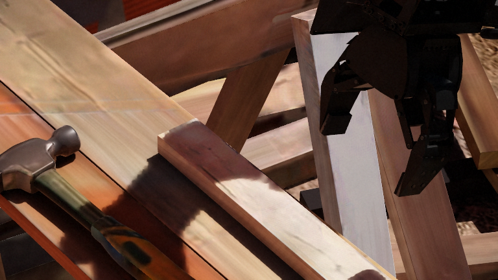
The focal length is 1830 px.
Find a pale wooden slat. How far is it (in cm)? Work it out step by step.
Location: (251, 205)
Edges: (252, 233), (286, 193)
Size in pixels = √((286 − 252)² + (233 − 193)²) = 52 px
Actual size ≈ 5.2 cm
Distance from the camera = focal length × actual size ÷ size in pixels = 1830 × 5.2 ÷ 52 = 183.0 cm
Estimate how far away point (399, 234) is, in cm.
221.5
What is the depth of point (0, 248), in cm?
257.9
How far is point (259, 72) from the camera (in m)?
2.400
